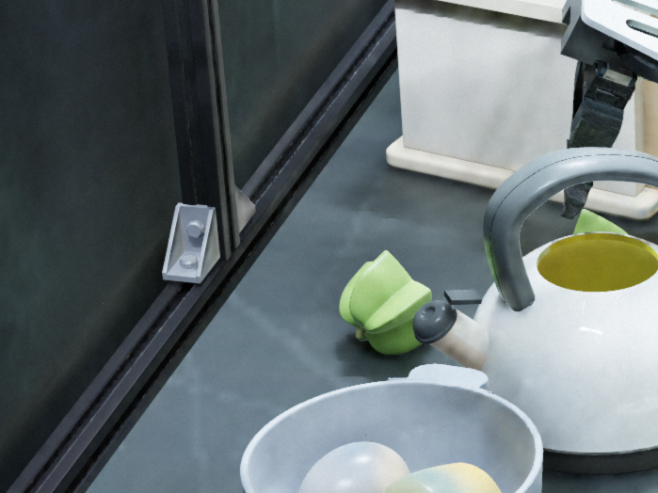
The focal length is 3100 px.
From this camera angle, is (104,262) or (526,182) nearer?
(526,182)

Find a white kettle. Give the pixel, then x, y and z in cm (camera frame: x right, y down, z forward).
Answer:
(633,372), at (12.8, 5.3, 130.1)

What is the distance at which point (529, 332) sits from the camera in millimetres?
1314

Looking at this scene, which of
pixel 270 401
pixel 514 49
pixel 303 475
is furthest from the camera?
pixel 514 49

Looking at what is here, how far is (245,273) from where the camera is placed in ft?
4.908

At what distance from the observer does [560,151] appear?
4.312ft

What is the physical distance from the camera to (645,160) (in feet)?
4.313

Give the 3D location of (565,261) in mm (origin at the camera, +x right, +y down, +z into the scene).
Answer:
(106, 7, 1393)

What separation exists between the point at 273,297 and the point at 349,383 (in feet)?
0.301

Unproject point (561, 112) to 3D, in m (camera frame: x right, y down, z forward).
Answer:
(0.114, -0.066, 1.519)

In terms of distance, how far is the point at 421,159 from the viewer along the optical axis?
5.161 ft

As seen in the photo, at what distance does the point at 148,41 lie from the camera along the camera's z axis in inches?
55.90

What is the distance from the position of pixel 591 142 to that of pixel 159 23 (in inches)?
8.43

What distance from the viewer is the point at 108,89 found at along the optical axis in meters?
1.381

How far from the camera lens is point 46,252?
4.375ft

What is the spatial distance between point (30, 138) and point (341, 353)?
199 millimetres

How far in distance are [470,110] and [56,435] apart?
12.57 inches

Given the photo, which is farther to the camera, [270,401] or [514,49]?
[514,49]
